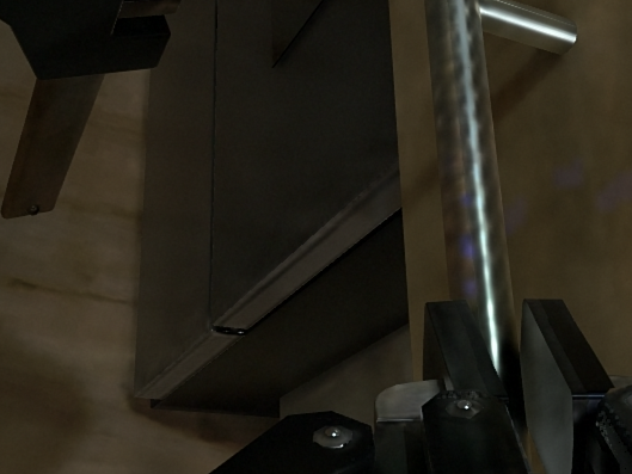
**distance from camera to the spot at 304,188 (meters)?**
Roughly 0.575 m

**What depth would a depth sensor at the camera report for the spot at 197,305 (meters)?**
Roughly 0.748 m

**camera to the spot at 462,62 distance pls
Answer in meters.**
Roughly 0.193 m

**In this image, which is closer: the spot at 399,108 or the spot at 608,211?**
The spot at 608,211

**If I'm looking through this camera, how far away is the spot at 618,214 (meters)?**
Roughly 0.194 m

